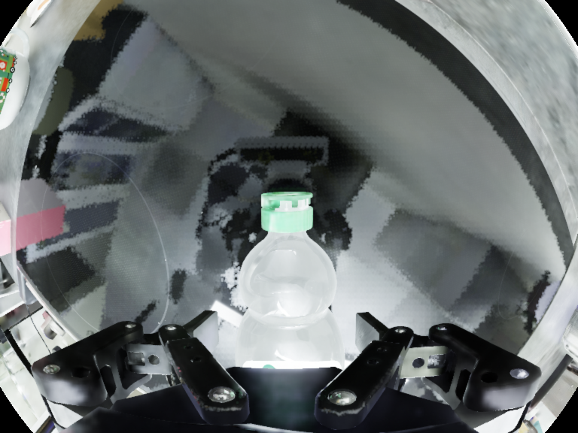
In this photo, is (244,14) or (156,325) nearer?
(244,14)

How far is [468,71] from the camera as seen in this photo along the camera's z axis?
0.457 feet

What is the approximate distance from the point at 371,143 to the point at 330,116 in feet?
0.116

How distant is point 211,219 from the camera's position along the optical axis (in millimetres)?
163

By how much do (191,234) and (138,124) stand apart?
0.102m

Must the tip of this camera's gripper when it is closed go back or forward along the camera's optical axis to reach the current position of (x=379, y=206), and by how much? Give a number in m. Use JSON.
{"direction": "forward", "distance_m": 0.026}

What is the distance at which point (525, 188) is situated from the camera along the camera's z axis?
0.158m

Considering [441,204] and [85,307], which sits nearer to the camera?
[441,204]

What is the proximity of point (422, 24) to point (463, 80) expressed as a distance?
6.4cm

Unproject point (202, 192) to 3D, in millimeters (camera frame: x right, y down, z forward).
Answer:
(-63, -17, 160)

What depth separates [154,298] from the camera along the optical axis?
176mm

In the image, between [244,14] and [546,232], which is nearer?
[244,14]

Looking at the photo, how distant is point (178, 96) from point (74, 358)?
0.174m

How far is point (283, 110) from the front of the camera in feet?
0.492

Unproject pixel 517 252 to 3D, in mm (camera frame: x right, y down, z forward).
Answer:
(263, 42, 171)

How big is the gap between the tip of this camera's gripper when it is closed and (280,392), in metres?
0.091

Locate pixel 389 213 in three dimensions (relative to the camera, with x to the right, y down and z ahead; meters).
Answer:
(0.075, -0.003, 0.163)

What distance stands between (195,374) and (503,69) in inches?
13.48

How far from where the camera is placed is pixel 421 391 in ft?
0.666

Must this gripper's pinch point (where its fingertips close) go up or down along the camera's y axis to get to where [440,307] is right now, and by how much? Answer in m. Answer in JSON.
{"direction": "down", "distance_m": 0.020}

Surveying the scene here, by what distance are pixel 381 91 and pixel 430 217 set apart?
106 mm

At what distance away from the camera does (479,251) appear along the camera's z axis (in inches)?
6.66

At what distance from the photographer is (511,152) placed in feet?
0.498

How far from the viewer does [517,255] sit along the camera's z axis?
0.171 m

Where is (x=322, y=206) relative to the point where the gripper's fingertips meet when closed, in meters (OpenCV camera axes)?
(0.025, -0.075, 0.026)
